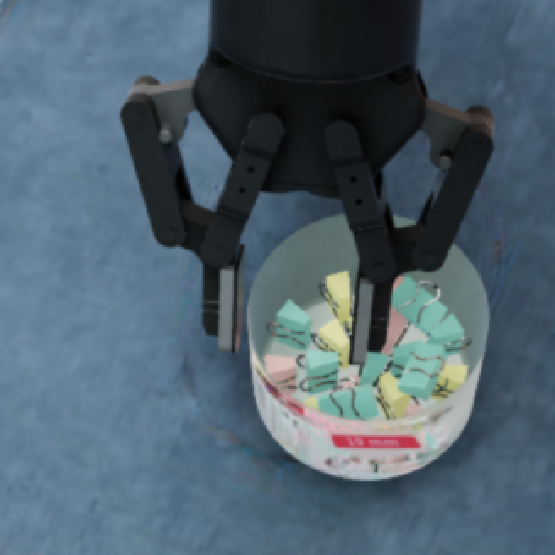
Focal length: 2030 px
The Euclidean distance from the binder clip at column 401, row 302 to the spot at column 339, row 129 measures 11.2 cm.
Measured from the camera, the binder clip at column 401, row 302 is 80.7 cm away.
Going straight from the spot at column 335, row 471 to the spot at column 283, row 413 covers 3.5 cm.
